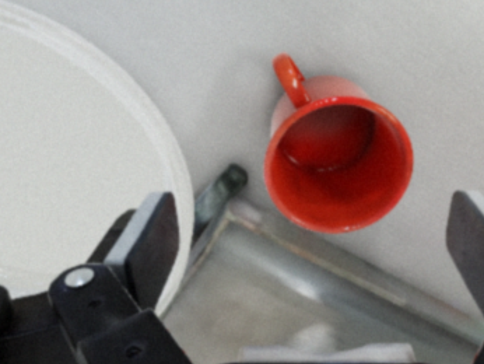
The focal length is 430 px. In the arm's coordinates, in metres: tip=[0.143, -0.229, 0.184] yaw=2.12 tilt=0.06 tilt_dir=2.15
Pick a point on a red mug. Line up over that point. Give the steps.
Red mug: at (358, 142)
Going straight down, the gripper lands at: (292, 99)
Offset right in the picture: about 0.055 m
Offset up in the picture: about -0.054 m
Picture right, in the arm's axes = (cos(yaw), sin(yaw)) = (cos(2.12), sin(2.12)) = (-0.522, 0.853)
Picture up, in the arm's axes = (-sin(yaw), cos(yaw)) = (-0.853, -0.522)
Move = offset right * picture right + offset up * picture up = 0.055 * (-0.522, 0.853) + (-0.054) * (-0.853, -0.522) = (0.017, 0.075) m
Target = tip + move = (0.143, -0.229) + (0.017, 0.075) = (0.160, -0.154) m
Distance to move = sqrt(0.017^2 + 0.075^2) = 0.077 m
Lined up before moving (within 0.02 m)? 0.077 >= 0.02, so no
